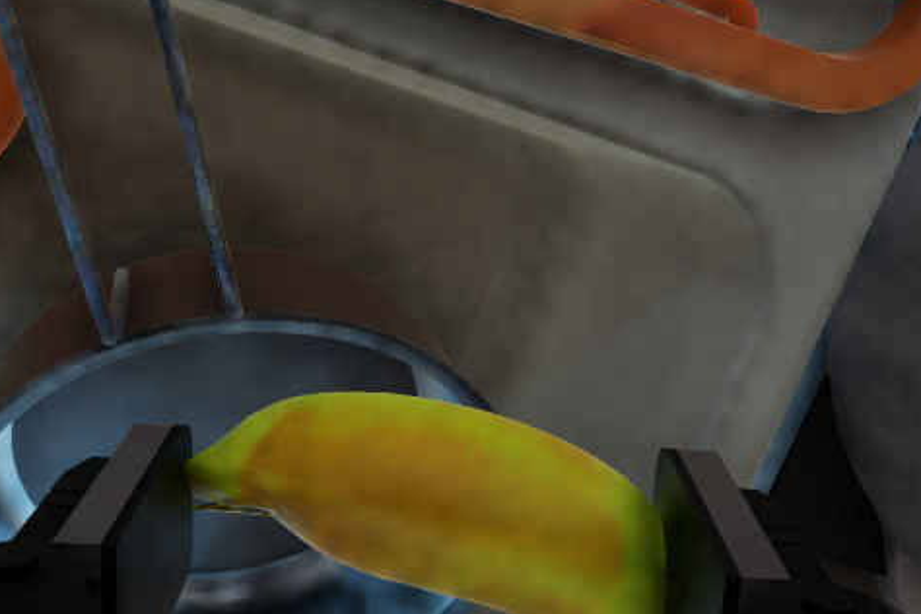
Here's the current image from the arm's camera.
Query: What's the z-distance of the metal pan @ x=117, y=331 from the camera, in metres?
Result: About 0.168 metres.
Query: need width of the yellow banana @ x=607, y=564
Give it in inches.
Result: About 0.9 inches.
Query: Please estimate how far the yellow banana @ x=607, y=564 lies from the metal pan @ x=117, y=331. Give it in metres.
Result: About 0.076 metres.
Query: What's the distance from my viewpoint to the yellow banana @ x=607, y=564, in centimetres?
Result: About 13.7 centimetres.
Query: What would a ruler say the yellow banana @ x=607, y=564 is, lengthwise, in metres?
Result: About 0.056 metres.
